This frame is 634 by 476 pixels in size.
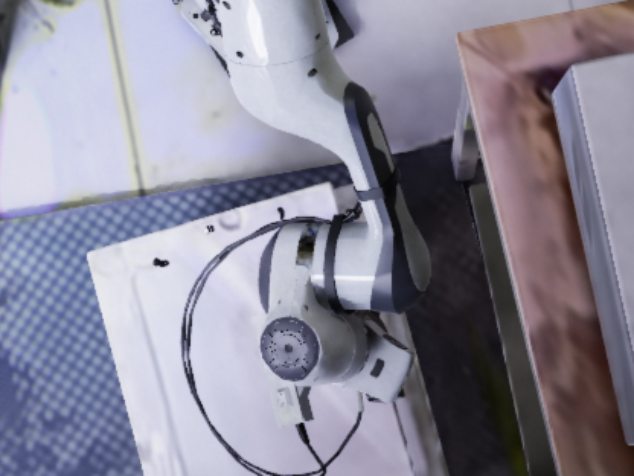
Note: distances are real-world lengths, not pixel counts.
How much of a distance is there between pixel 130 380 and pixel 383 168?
510 millimetres

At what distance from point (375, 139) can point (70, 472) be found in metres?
0.819

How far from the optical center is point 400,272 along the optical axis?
96.29 inches

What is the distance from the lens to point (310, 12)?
236.2 centimetres

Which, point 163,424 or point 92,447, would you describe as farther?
point 92,447

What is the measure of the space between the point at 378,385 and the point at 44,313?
0.635 meters

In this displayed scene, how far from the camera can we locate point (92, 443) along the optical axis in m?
3.022

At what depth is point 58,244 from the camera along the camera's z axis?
304.8cm

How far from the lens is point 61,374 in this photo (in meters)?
3.031

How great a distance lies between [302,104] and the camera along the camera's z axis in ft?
7.818

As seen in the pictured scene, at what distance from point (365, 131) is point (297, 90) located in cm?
8.4

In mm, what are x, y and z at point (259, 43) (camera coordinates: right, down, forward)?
(-58, -197, 2355)

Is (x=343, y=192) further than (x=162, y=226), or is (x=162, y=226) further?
(x=162, y=226)

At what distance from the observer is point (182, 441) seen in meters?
2.756

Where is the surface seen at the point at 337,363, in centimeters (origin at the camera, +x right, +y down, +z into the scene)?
(2.2, 13.5, 248.2)

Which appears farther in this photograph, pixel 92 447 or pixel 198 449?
pixel 92 447

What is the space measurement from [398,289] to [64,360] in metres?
0.724

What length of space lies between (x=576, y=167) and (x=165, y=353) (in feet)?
2.492

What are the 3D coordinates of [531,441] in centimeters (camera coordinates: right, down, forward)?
(26.4, 25.1, 284.4)

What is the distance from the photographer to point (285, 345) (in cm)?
245.8

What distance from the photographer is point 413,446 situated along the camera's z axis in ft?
9.453
